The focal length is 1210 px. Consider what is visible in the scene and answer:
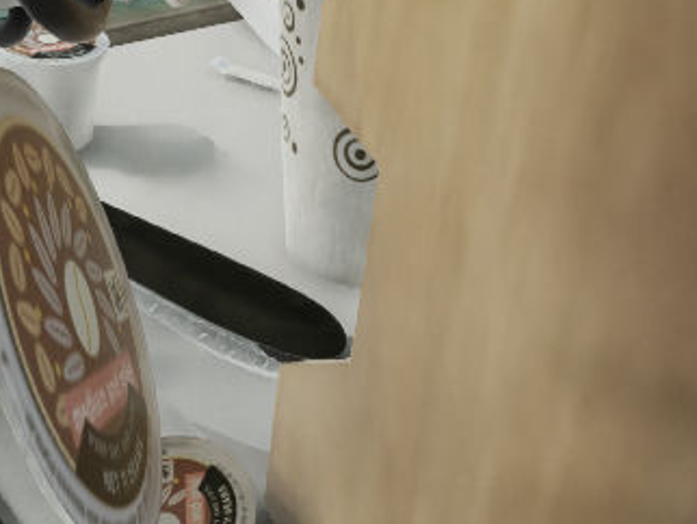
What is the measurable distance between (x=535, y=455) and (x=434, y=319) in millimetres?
39

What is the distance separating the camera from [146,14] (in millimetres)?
951

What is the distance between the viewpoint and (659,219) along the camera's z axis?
0.536 ft

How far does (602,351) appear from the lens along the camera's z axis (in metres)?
0.179

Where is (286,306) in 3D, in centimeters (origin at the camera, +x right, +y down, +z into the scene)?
(-2.0, 1.5, 39.9)

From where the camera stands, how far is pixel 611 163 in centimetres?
17.2

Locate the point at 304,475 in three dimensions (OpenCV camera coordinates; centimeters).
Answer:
(-1.1, 5.4, 31.1)

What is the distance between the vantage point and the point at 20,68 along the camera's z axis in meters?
0.476

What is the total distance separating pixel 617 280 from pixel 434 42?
0.217 feet

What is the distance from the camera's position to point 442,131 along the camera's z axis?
0.720 feet

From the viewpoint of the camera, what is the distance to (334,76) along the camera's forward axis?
0.868 ft

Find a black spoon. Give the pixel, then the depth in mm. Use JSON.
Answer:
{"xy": [195, 291], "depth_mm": 395}

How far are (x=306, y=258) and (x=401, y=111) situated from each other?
0.216 metres

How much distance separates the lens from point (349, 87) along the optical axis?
257 mm
